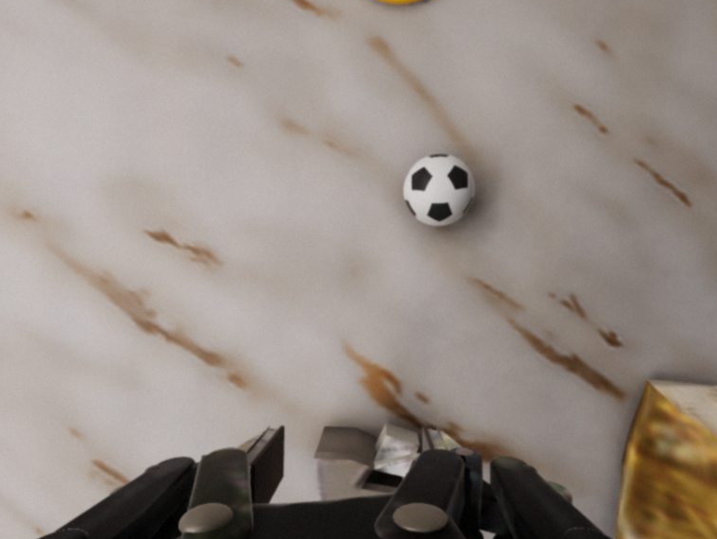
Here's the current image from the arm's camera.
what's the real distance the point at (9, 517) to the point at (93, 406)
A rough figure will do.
0.08 m

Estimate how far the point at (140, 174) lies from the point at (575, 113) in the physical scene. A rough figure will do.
0.23 m

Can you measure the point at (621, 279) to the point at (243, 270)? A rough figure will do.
0.21 m

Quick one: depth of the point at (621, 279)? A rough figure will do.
0.19 m

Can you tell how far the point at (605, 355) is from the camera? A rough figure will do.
0.19 m

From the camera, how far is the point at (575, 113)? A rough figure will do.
0.19 m

